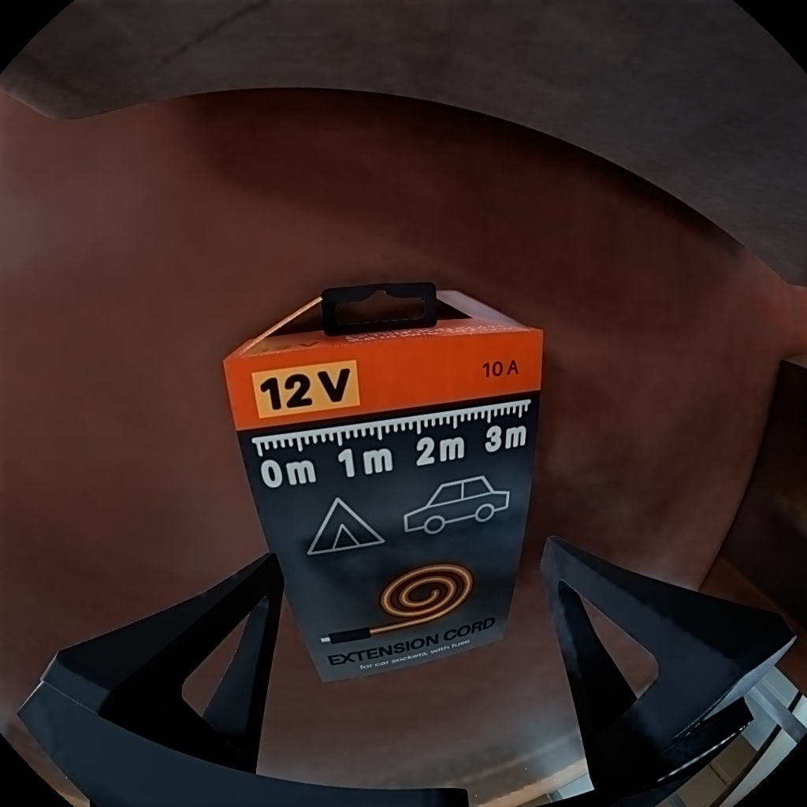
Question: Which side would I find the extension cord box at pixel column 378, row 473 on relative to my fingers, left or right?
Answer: left

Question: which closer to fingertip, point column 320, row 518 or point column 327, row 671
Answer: point column 320, row 518

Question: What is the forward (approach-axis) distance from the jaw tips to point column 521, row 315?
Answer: 91 millimetres

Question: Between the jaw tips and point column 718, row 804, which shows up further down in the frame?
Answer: point column 718, row 804

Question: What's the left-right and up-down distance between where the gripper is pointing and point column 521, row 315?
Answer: 58 millimetres right; 69 millimetres up

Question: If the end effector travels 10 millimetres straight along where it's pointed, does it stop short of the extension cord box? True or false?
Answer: true

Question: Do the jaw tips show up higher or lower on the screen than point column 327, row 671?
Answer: higher

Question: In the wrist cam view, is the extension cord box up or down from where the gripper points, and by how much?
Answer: 22 millimetres up

